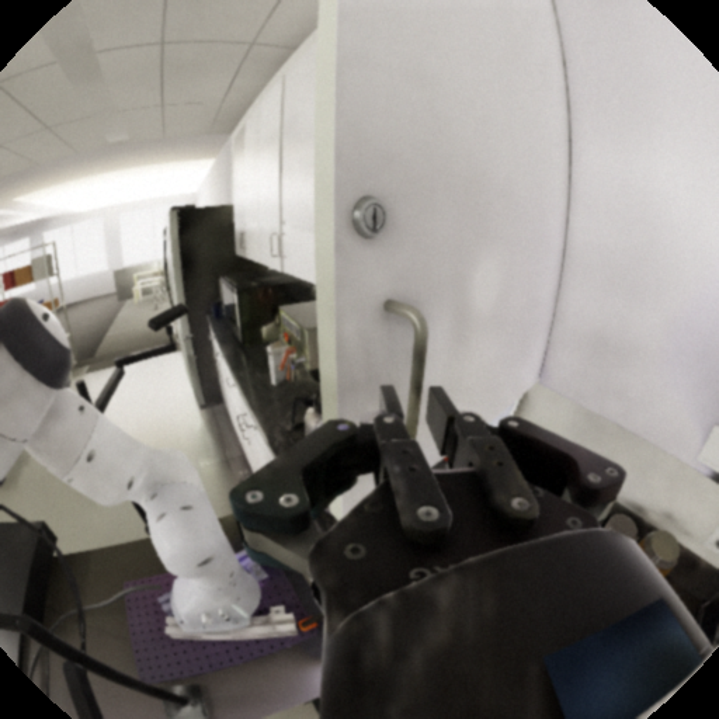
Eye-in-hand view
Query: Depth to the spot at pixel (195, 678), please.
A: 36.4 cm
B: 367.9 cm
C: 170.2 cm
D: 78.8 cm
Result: A
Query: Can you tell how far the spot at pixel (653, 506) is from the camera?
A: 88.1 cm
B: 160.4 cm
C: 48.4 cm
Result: C
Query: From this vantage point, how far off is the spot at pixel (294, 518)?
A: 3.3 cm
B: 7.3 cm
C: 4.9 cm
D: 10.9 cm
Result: B
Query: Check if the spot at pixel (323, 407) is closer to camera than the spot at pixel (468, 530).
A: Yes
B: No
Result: B
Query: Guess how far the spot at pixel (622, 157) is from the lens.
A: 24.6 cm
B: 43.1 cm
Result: A
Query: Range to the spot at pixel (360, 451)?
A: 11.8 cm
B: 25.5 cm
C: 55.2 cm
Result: A
